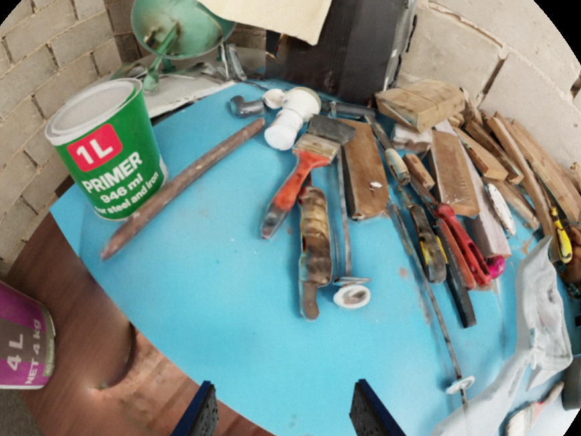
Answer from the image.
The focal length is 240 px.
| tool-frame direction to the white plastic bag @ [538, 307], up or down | down |
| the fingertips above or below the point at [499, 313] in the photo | below |
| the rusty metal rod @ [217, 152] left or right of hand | left |
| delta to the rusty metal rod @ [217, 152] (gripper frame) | 7.7 cm left / 19.2 cm up / 17.2 cm forward |
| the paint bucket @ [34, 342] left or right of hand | left |
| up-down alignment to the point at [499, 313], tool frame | 1.3 cm down |
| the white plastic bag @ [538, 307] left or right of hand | right |
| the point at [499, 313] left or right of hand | right |
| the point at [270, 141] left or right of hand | left |
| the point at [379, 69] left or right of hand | right |
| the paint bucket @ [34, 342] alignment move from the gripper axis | 41.9 cm left / 9.3 cm down |
